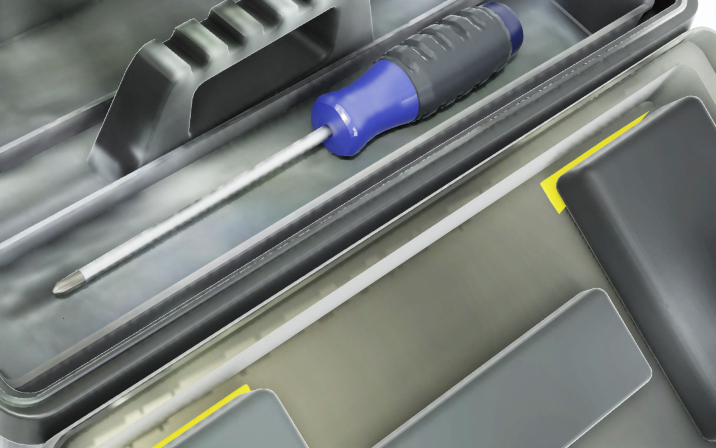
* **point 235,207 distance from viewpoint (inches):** 28.6
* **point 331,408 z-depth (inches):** 27.4
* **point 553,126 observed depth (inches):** 29.6
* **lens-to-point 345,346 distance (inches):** 27.8
